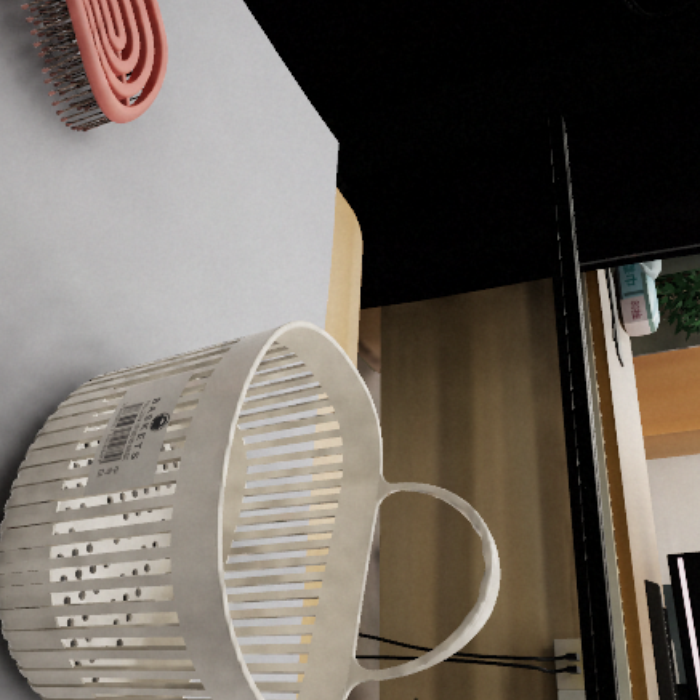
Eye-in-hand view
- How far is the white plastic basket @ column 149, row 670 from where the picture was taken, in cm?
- About 26.0 centimetres from the camera.
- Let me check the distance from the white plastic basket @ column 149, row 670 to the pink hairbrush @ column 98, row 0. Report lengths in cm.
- Close to 27.2 centimetres.
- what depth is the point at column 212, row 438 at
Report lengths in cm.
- 26.4 centimetres or so.
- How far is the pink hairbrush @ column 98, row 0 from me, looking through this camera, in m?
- That's 0.356 metres.
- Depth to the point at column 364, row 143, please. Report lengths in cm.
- That's 161.9 centimetres.
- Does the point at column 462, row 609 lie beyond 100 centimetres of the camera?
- yes
